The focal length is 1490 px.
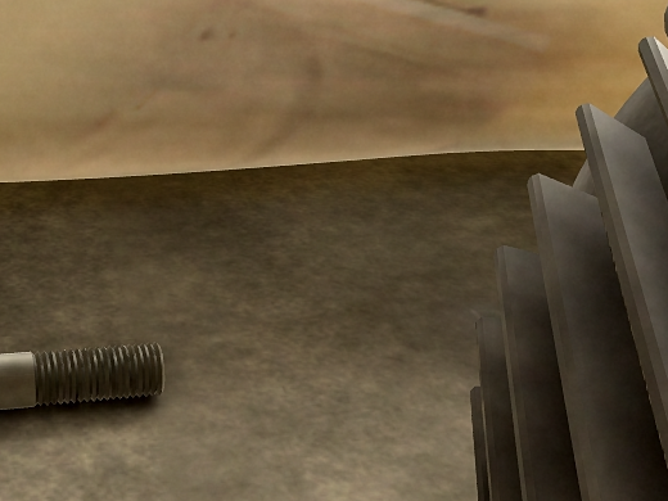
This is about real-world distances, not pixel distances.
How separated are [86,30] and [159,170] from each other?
0.350 feet

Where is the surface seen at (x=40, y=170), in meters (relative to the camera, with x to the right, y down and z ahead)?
(-0.133, -0.036, 0.667)

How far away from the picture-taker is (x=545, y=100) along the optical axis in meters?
0.696

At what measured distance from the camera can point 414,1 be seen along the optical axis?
64.2 centimetres

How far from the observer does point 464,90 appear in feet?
2.220

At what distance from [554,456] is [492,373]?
5.8 centimetres

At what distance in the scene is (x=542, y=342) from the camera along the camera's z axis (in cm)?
31.6

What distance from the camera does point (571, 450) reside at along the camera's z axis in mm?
285

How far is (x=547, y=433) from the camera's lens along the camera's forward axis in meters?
0.288

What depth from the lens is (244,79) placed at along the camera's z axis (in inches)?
25.16

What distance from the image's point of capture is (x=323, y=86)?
2.146ft

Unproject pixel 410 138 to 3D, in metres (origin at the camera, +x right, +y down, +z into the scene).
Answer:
(0.036, -0.053, 0.703)

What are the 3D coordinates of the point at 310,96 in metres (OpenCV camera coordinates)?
(-0.011, -0.068, 0.657)

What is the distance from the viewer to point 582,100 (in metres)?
0.702
